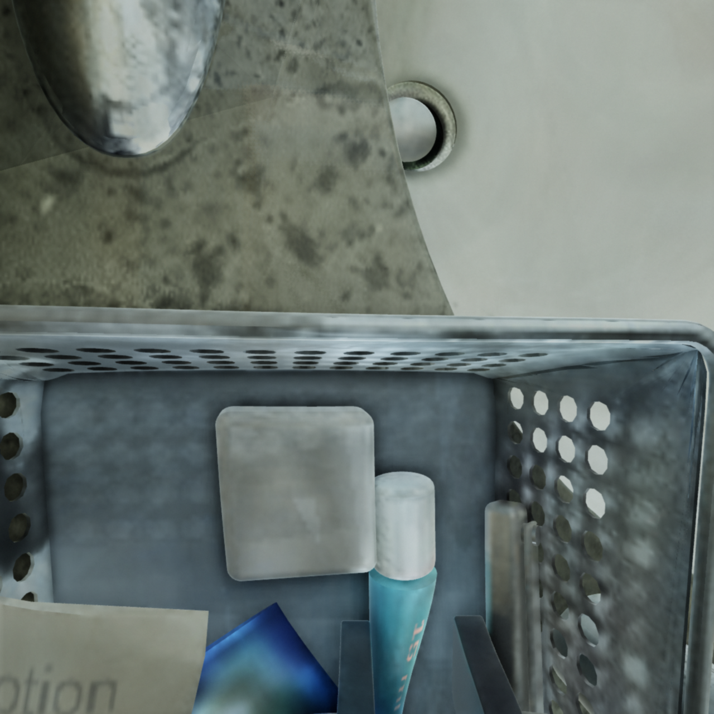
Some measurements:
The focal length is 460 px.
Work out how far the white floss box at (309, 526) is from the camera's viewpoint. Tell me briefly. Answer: The white floss box at (309, 526) sits about 112mm away.
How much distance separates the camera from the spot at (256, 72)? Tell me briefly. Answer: Looks like 124mm.
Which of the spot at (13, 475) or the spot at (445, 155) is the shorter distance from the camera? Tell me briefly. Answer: It looks like the spot at (13, 475) is nearer.
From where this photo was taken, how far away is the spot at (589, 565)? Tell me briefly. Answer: The camera is 108mm from the spot at (589, 565).
